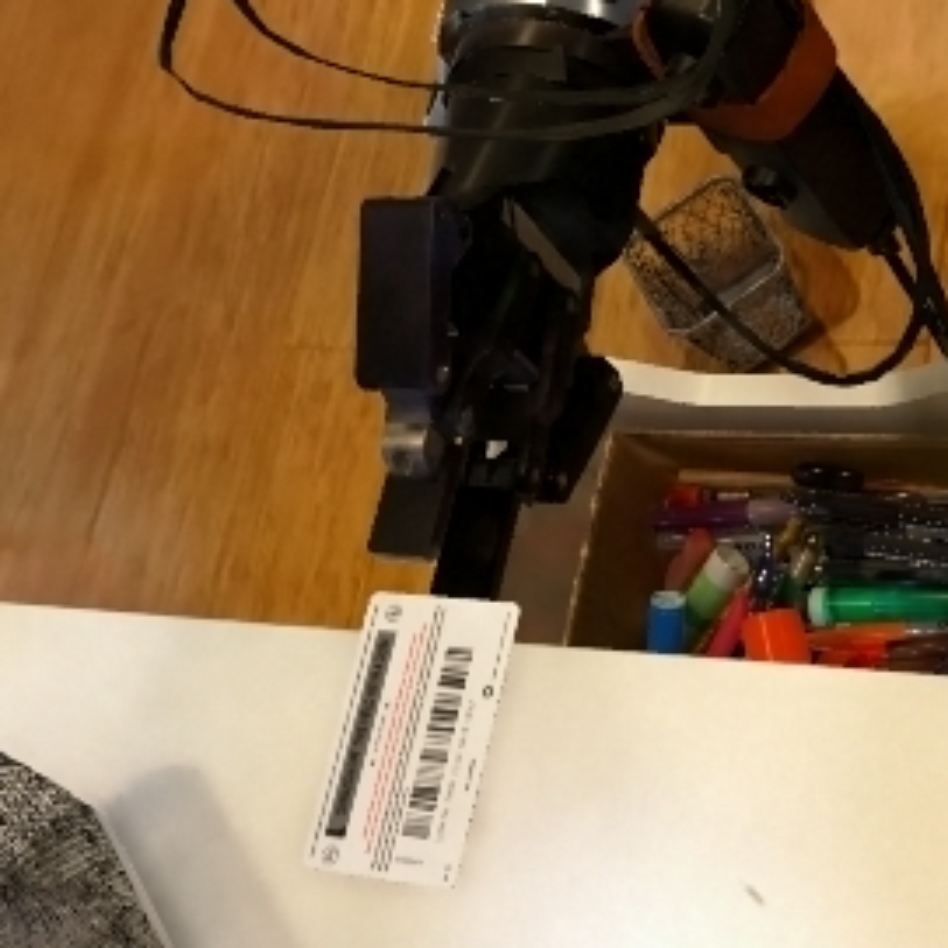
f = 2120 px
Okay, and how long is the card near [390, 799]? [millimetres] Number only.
85
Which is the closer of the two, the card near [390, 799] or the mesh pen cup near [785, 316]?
card
